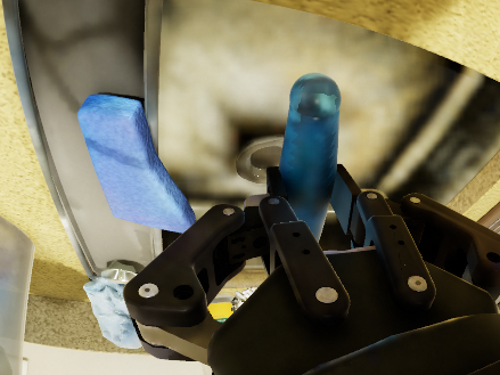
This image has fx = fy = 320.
- forward gripper travel left to the blue sponge (inches): 1.1
- the blue sponge lateral displacement from the fingertips (inches; count right as positive): -4.2
